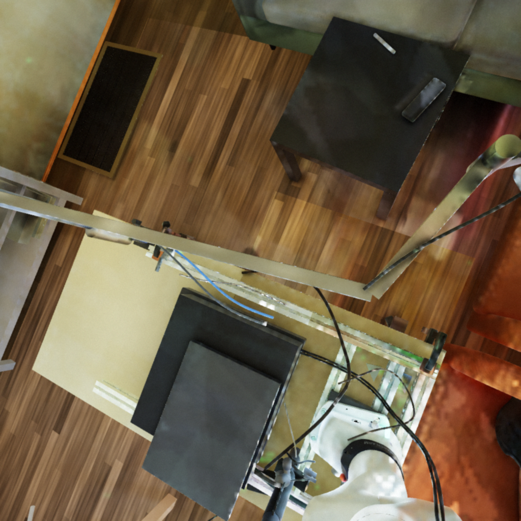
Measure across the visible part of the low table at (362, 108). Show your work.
True size ≈ 53.6 cm
Edge pixels: (301, 77), (425, 140)
Size in pixels = √((425 - 301)² + (140 - 77)²) = 139 px
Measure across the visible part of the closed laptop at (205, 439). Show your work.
True size ≈ 36.5 cm
Edge pixels: (184, 494), (236, 360)
Size in pixels = √((236 - 184)² + (494 - 360)²) = 144 px
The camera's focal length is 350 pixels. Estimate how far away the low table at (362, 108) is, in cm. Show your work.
Depth = focal length · true size / size in pixels = 350 · 53.6 / 139 = 135.0 cm
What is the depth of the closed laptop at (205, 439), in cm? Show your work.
Depth = focal length · true size / size in pixels = 350 · 36.5 / 144 = 88.7 cm
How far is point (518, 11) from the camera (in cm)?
121.9
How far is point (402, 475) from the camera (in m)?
0.728
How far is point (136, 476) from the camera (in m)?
1.895
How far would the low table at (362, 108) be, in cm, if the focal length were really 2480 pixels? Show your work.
Depth = focal length · true size / size in pixels = 2480 · 53.6 / 139 = 956.3 cm
